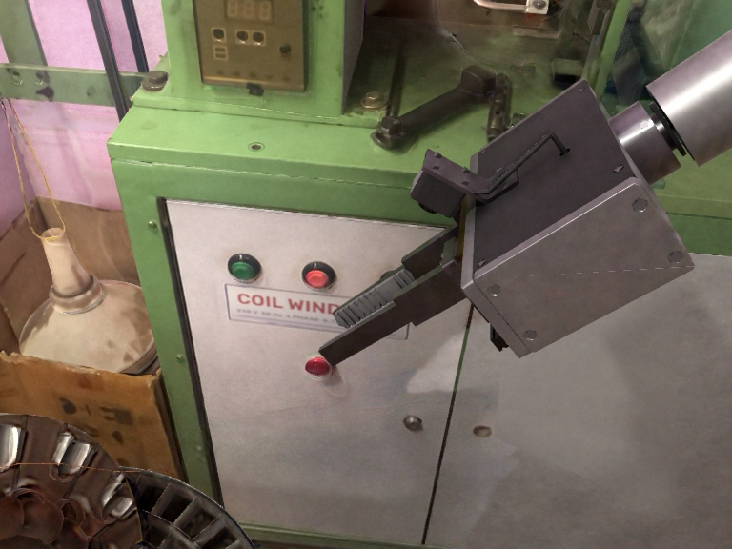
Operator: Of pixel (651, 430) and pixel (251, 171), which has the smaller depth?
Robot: Pixel (251, 171) is closest.
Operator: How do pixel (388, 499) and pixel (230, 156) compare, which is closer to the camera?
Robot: The closer one is pixel (230, 156).
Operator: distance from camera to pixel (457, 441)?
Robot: It's about 0.834 m away.
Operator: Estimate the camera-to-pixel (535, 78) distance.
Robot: I'd say 0.706 m.
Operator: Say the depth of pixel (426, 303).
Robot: It's roughly 0.345 m from the lens.
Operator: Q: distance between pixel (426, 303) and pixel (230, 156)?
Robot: approx 0.311 m
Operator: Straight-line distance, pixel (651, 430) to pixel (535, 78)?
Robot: Approximately 0.414 m.
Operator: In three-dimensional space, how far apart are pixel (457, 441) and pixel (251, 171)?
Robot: roughly 0.433 m
